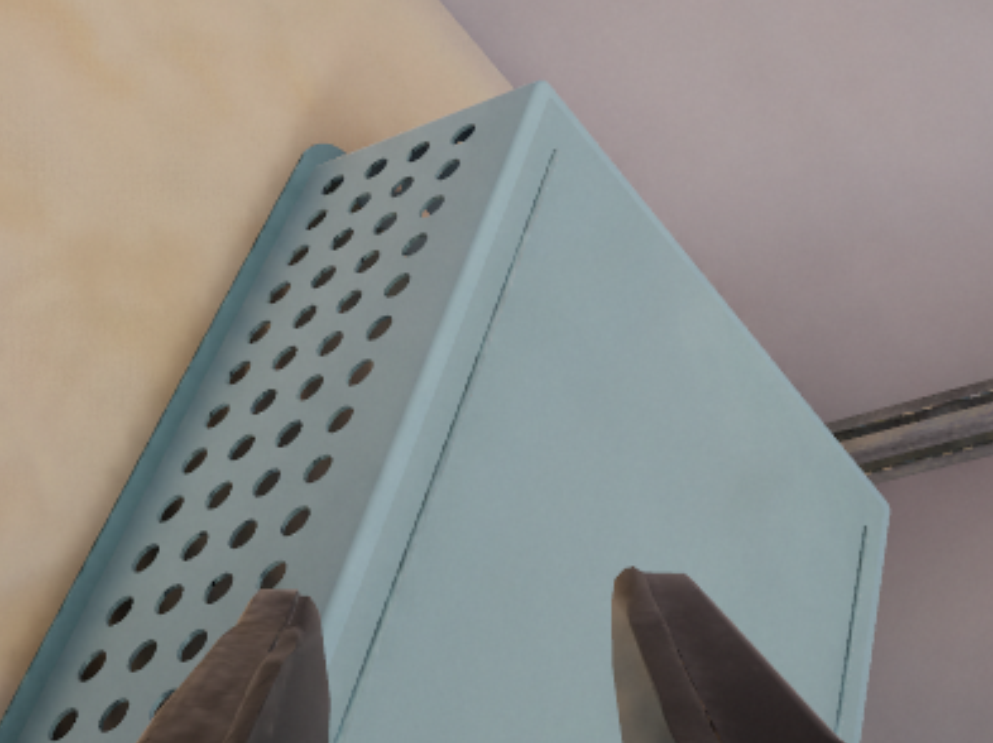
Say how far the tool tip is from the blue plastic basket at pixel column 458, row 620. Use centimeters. 25.2cm
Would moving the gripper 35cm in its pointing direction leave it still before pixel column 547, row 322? No
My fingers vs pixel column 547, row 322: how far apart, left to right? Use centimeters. Right 2.0cm
